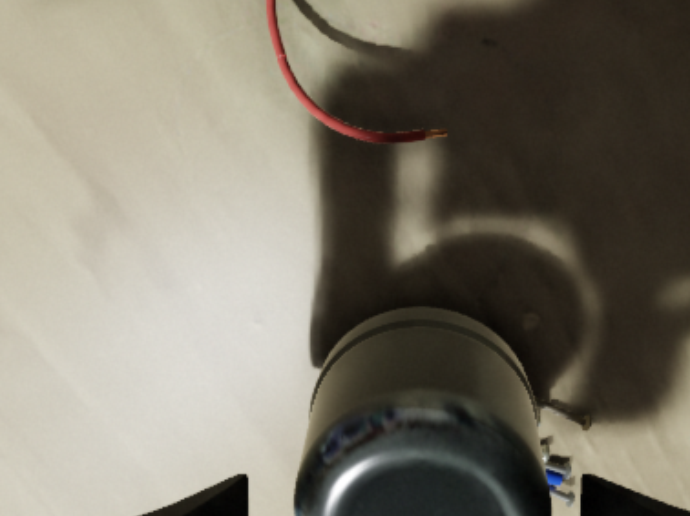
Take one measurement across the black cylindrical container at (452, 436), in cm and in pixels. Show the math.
Real span ≈ 5.9 cm
Endpoints: (307, 436), (538, 436)
Span in the image = 538 - 307 = 231 px
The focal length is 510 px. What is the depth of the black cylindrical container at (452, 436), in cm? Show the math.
Distance = focal length × real span / span in the image = 510 × 5.9 / 231 = 13.0 cm
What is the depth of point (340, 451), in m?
0.120
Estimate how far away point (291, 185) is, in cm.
15.6
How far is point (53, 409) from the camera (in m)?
0.176
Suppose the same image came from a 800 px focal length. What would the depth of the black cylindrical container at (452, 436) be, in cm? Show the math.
Distance = focal length × real span / span in the image = 800 × 5.9 / 231 = 20.4 cm
